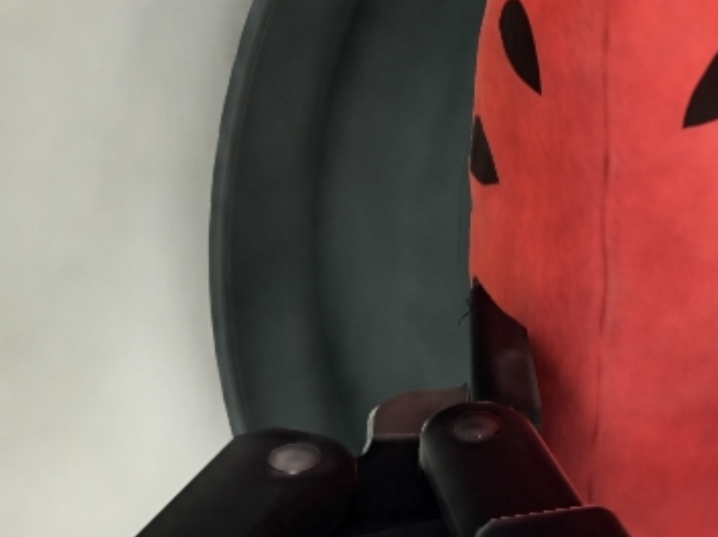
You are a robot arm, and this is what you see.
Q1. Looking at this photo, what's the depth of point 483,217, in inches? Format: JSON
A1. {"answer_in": 6.2}

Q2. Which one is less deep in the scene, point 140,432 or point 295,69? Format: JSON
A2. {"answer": "point 295,69"}

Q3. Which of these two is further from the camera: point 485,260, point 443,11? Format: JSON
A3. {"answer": "point 443,11"}

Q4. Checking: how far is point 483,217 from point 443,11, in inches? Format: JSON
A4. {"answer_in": 2.5}

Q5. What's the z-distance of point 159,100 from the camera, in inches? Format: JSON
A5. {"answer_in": 8.7}

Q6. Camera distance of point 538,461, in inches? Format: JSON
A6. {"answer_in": 4.6}

